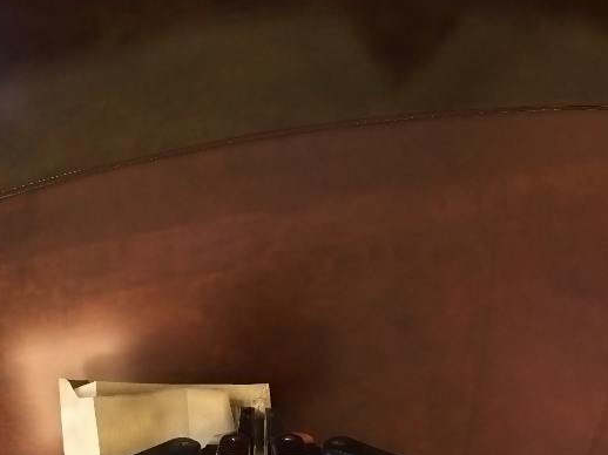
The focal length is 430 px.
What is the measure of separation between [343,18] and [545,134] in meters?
0.144

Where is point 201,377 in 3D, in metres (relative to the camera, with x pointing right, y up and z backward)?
(-0.053, -0.078, -0.212)

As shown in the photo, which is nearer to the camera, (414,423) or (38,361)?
(38,361)

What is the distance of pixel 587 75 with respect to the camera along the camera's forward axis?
25.8 centimetres

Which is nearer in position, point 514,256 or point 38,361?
point 38,361

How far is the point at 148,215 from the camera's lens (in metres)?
0.213

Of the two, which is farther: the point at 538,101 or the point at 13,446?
the point at 538,101

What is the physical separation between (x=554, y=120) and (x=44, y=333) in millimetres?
336

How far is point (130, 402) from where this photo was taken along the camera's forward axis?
0.164 metres

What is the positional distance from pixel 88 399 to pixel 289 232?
12.6cm

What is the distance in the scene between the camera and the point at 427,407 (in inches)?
8.96

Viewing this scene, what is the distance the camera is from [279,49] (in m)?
0.229

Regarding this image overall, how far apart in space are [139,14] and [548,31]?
0.891ft

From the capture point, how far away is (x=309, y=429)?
0.218 m

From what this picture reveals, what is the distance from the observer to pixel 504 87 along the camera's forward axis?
0.805 feet

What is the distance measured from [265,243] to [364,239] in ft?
0.170

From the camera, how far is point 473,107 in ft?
0.789

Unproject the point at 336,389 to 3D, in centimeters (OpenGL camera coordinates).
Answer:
(1.9, -8.7, -22.1)

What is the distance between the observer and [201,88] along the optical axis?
0.725ft

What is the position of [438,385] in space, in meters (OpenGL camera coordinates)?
(0.079, -0.088, -0.229)

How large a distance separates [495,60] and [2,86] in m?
0.303
